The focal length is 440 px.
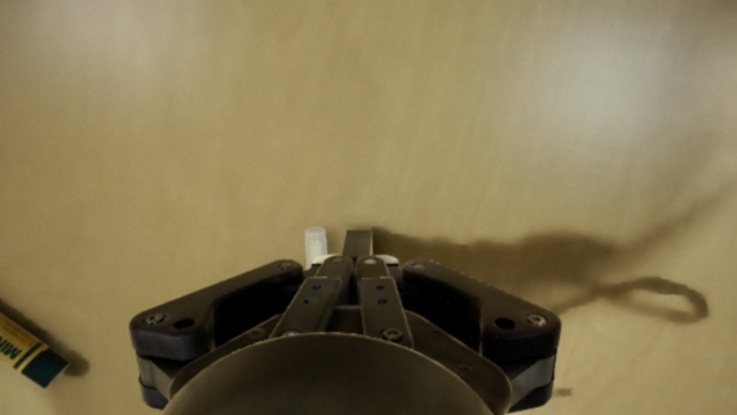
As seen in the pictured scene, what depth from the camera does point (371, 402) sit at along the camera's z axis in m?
0.062

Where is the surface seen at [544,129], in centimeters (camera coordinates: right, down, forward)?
(8.1, -3.6, 19.8)

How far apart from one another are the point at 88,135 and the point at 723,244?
31.1cm

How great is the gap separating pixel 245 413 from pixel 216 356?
0.058 m

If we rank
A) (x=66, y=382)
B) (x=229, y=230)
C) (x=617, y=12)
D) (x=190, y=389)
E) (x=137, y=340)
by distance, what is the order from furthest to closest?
(x=66, y=382) > (x=229, y=230) > (x=617, y=12) > (x=137, y=340) > (x=190, y=389)

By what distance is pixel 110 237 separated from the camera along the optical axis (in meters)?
0.221

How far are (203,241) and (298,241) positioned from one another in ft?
0.155

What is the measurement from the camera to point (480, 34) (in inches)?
7.37

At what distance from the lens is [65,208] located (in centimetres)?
21.7

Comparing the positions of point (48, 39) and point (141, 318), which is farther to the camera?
point (48, 39)

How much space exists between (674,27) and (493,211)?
0.110 meters

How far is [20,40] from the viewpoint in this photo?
0.195 m

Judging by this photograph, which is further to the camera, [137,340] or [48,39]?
[48,39]

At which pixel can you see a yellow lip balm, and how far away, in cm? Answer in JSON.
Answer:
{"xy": [49, 367], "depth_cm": 22.9}

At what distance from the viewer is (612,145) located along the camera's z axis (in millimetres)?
199

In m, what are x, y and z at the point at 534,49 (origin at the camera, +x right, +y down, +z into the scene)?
(0.073, -0.069, 0.188)

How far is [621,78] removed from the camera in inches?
7.49

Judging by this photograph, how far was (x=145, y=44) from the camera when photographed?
193 millimetres
